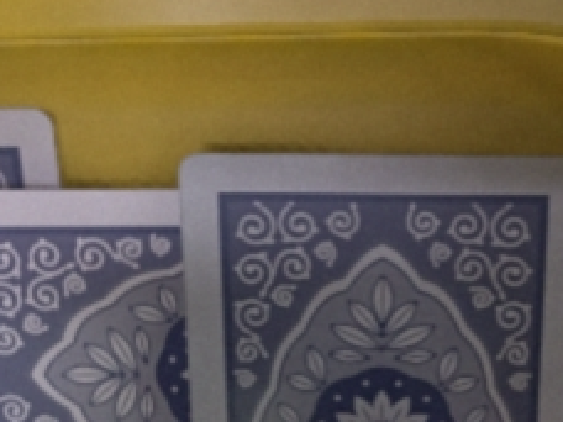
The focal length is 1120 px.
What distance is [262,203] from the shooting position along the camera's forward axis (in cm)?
15.8

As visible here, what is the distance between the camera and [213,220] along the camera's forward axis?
15.9cm

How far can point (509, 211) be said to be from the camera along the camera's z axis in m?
0.154

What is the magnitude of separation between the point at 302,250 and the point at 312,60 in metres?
0.027

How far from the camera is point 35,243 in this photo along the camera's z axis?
0.165 m

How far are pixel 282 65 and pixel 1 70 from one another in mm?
40

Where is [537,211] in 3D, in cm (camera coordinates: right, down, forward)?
(3.6, 0.0, 15.4)

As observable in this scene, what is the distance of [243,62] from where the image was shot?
6.15 inches

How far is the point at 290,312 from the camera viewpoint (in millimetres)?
162

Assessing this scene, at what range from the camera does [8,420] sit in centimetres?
17.3

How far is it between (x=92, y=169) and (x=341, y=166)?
1.48 inches

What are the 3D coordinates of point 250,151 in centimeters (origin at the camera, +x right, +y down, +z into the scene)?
(-0.4, -0.8, 16.2)

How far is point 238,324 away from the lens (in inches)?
6.42
